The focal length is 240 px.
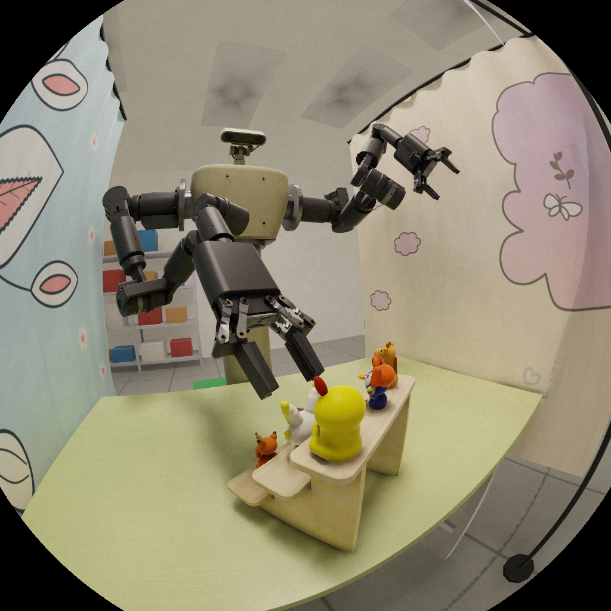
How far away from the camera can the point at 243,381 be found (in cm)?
68.9

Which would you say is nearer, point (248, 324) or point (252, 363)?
point (252, 363)

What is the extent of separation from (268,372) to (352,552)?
0.220 meters

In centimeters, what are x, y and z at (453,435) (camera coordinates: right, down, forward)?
(26.2, 23.1, 33.5)

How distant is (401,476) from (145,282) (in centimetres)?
61.3

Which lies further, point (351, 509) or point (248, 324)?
point (248, 324)

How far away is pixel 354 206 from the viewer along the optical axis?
0.676 m

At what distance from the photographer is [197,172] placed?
0.587 m

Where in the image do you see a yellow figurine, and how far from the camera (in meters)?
(335, 416), 0.140 meters

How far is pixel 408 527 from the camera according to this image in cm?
17.7

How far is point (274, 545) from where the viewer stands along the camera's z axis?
0.562 ft

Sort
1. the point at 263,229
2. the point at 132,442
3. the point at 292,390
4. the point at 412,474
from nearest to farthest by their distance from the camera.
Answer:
the point at 412,474, the point at 132,442, the point at 292,390, the point at 263,229

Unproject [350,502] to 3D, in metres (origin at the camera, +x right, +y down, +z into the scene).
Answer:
(0.037, 0.161, 0.153)

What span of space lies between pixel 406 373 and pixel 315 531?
0.565 m

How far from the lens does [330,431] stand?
0.469 feet

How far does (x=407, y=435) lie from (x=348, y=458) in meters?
0.299

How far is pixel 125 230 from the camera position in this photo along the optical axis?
0.478 metres

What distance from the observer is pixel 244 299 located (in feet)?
0.861
